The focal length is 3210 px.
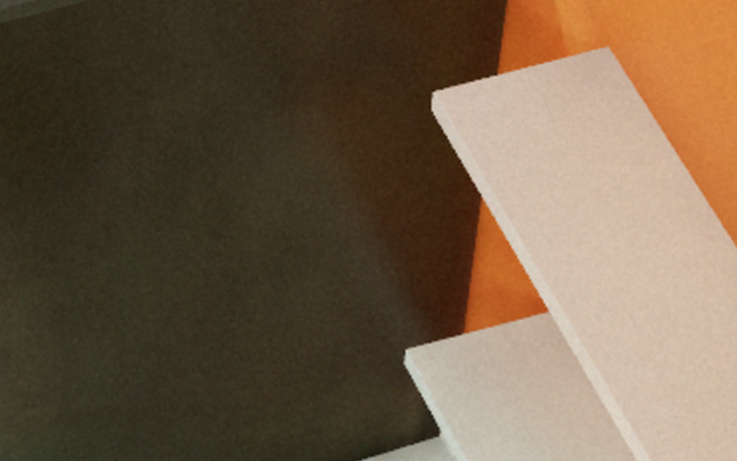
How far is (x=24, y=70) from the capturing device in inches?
130.13

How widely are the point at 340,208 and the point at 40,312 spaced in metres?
0.36

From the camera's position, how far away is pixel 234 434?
12.951 ft

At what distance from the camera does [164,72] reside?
3.40m

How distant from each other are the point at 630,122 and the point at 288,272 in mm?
639

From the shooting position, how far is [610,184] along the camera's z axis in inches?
125.40

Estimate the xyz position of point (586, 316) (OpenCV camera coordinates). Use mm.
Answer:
(209, 82, 3072)

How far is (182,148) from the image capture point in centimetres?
350.2

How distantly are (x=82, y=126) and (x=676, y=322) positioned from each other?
711 millimetres

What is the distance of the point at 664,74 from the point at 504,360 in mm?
508

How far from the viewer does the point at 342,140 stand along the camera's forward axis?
3.61 metres

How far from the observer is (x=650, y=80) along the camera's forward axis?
10.608 feet

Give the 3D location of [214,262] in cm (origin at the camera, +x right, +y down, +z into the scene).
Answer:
(-17.5, 3.7, 367.6)

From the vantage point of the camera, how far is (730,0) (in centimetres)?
300.7

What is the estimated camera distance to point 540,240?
10.267 ft

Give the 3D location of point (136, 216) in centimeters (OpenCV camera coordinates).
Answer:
(-25.6, -1.5, 355.6)
